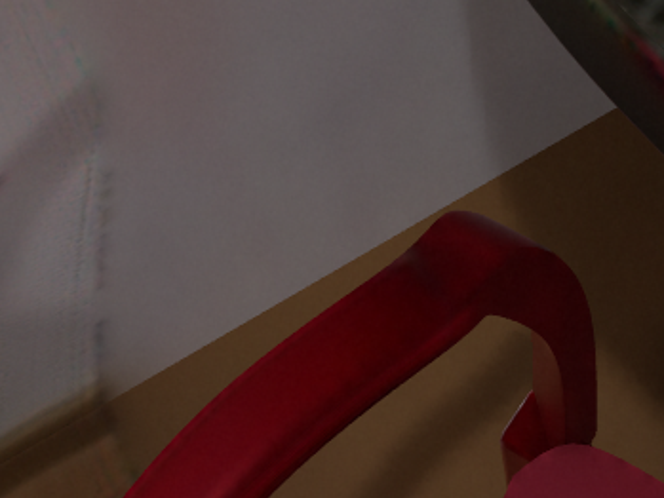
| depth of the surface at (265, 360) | 33 cm |
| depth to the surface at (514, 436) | 56 cm |
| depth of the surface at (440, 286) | 35 cm |
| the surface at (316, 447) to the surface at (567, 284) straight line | 13 cm |
